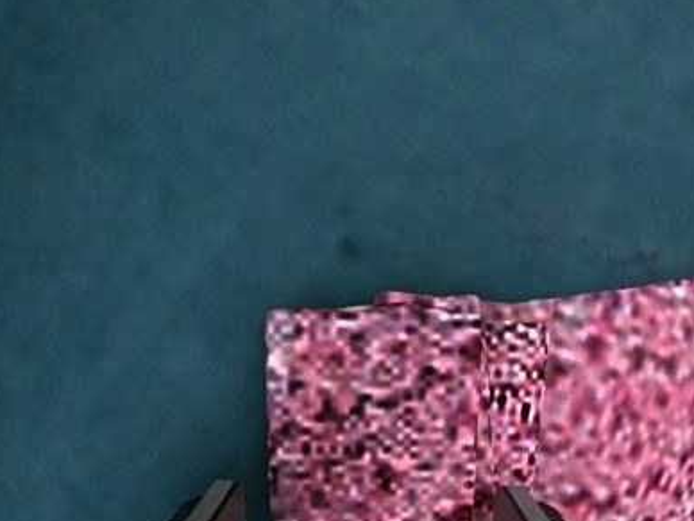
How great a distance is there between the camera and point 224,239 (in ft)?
0.52

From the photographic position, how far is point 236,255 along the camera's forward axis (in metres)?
0.16

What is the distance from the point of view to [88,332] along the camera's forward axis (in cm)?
15.9

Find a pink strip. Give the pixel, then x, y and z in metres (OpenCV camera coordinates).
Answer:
(637, 389), at (0.087, 0.037, 0.150)

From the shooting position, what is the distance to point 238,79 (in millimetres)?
158

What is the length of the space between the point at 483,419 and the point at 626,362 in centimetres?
4.7

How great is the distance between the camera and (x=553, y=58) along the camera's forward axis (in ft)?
0.51

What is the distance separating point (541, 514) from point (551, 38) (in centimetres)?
13.3

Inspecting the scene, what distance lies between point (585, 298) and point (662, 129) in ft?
0.20

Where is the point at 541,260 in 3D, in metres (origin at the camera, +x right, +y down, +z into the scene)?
(0.055, -0.001, 0.154)

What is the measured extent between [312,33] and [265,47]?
0.01m

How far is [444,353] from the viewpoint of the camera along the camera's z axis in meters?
0.15

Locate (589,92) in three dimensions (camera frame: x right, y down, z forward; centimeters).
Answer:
(7.2, -5.2, 15.5)

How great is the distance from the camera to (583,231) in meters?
0.15

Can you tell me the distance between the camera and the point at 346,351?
146 millimetres
